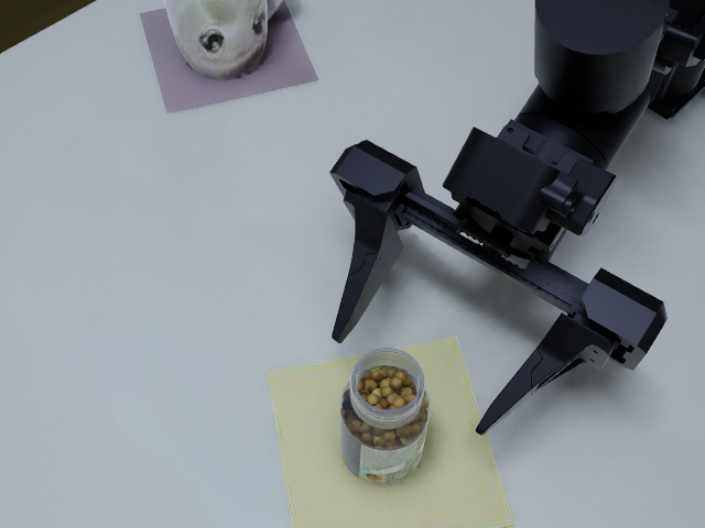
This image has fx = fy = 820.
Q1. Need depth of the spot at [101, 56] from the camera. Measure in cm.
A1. 65.0 cm

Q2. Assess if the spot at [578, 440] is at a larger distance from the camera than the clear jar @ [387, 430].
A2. yes

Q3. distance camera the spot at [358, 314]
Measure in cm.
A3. 45.0 cm

